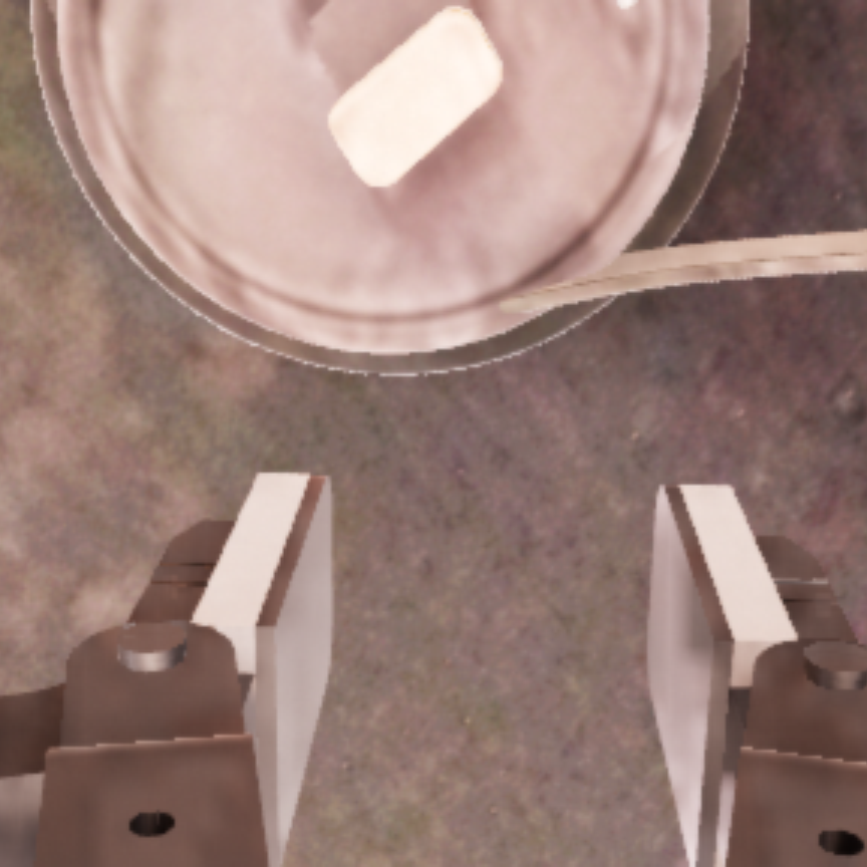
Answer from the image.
Is the robot's tool lined up with the point at <615, 19>, allowing 0.037 m of error?
Answer: No.
Operator question: is the point at <714, 362> to the gripper's left in this view?
Answer: No.
What's the along-axis gap between the gripper tips and the point at <714, 362>?
Answer: 0.124 m.
The point at <615, 19>: how far in front of the fingers, along the direction the hand points?
Answer: 0.052 m.
